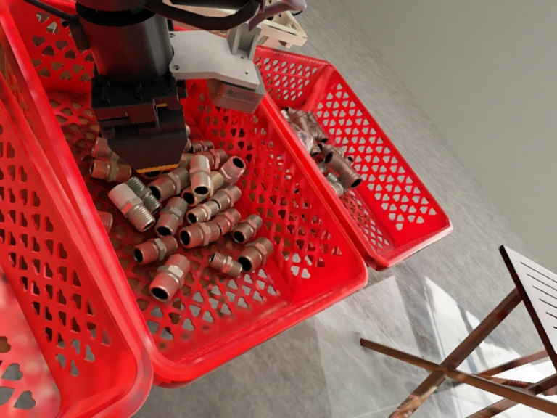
The distance from the camera to the wooden folding table at (522, 272) is 1009mm.
In the real scene, the red basket at (342, 282) and point (222, 56) are separated by 233mm, point to point.
The distance from the camera to the straight fitting at (203, 185) comes out to 399mm.
